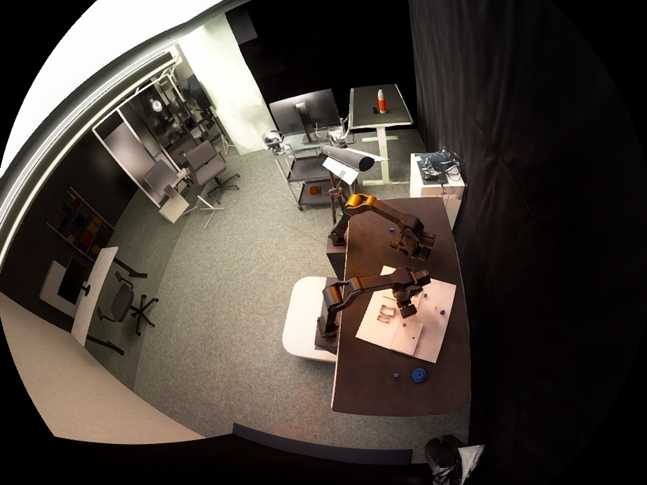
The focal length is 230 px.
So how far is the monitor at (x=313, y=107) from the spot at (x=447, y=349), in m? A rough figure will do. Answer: My estimate is 2.0 m.
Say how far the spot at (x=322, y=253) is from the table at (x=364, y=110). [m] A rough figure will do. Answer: The distance is about 1.6 m.
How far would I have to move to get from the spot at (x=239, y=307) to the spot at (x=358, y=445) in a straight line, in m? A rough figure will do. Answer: About 1.7 m.
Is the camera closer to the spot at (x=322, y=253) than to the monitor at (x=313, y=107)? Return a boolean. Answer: false
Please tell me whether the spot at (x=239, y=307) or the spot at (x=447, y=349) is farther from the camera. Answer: It would be the spot at (x=239, y=307).
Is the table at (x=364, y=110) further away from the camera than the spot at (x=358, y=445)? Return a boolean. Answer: true
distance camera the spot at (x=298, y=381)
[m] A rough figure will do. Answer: Roughly 1.7 m from the viewpoint.
